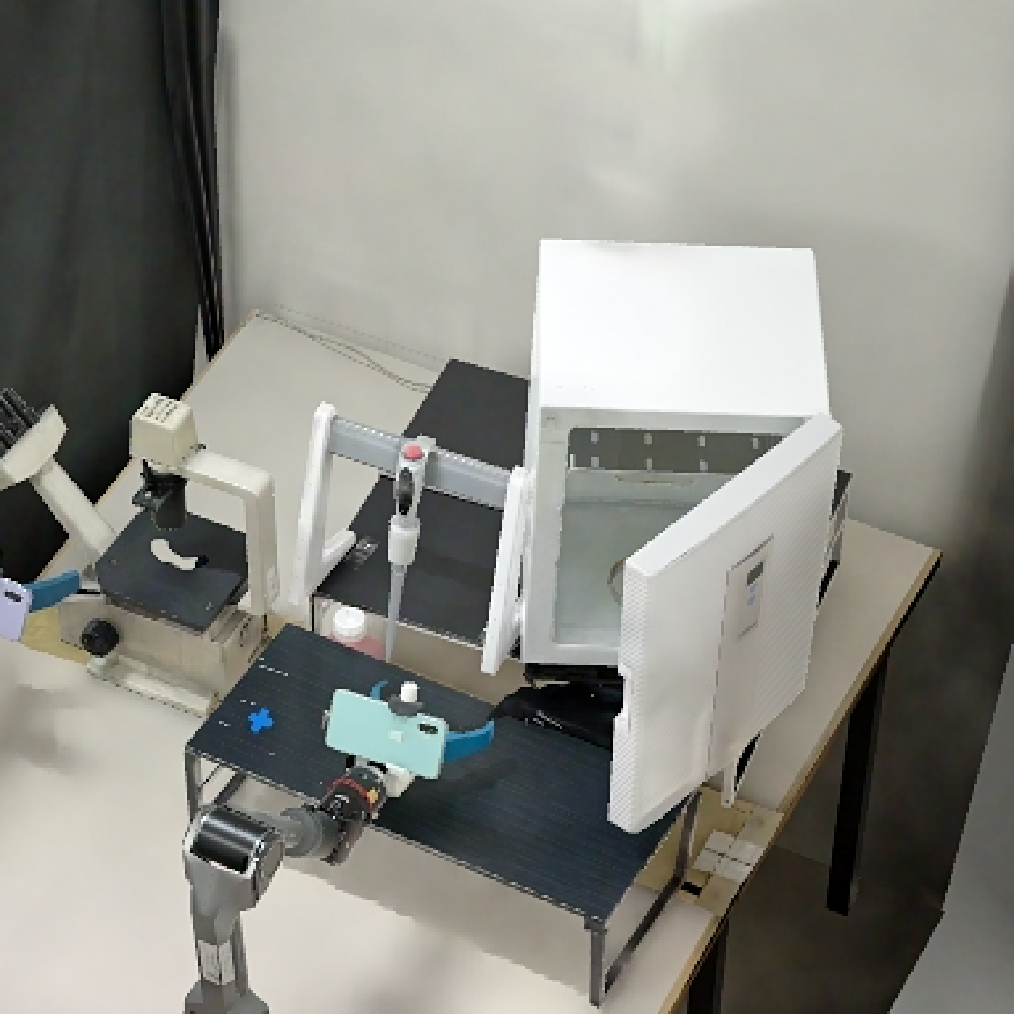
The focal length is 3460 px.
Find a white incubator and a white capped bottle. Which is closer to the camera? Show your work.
White incubator: at (724, 534), depth ~ 389.0 cm
White capped bottle: at (355, 621), depth ~ 441.2 cm
Compare the depths: 389.0 < 441.2
Answer: white incubator
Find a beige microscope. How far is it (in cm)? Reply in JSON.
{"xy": [149, 627], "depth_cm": 454.0}
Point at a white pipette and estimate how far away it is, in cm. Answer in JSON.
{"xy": [400, 553], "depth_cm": 433.3}
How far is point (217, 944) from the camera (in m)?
3.84
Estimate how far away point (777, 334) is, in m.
4.14
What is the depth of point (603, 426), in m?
4.06
